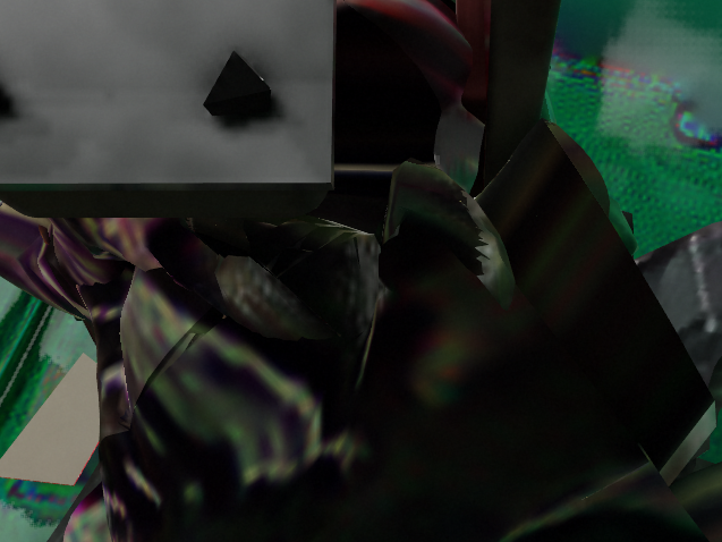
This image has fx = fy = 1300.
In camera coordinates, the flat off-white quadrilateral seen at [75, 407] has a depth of 34.1 centimeters.
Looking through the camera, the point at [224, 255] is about 10.6 centimeters away.
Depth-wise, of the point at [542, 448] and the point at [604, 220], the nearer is the point at [542, 448].
